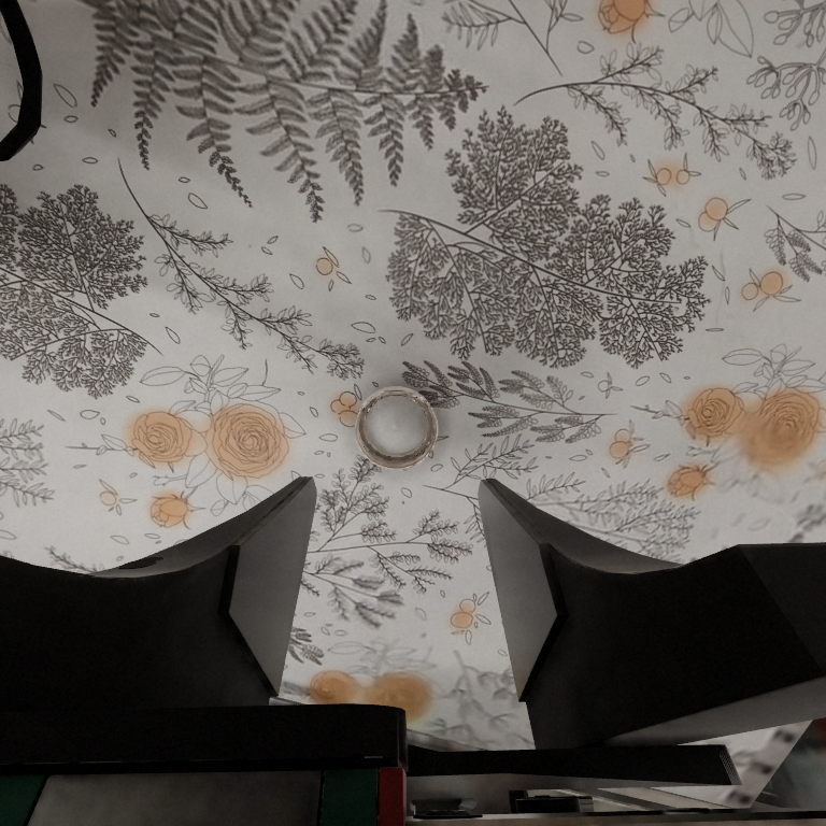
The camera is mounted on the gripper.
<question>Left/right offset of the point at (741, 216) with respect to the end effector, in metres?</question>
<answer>right by 0.161 m</answer>
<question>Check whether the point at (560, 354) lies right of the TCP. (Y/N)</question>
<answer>Y</answer>
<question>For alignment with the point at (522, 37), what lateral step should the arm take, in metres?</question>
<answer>right by 0.052 m</answer>
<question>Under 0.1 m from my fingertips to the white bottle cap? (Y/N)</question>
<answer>Y</answer>
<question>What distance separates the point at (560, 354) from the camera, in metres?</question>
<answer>about 0.198 m</answer>
